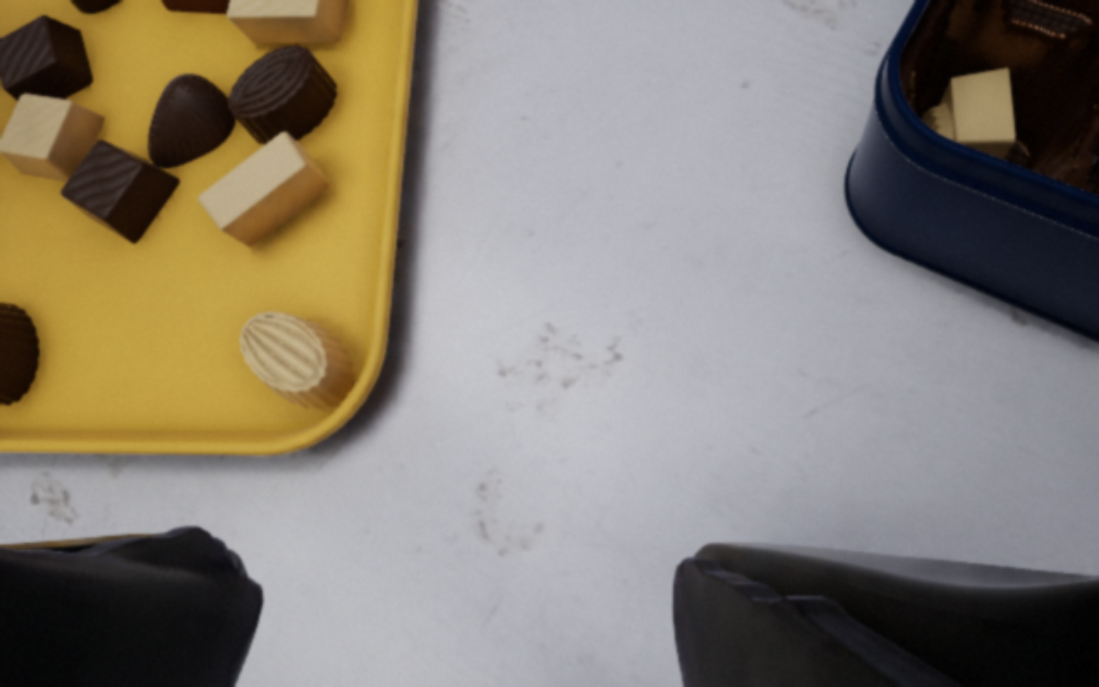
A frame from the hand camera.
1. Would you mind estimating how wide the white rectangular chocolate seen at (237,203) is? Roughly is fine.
2 cm.
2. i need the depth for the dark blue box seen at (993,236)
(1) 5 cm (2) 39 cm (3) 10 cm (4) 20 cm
(4)
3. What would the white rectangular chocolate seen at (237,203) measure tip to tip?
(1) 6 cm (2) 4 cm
(2)
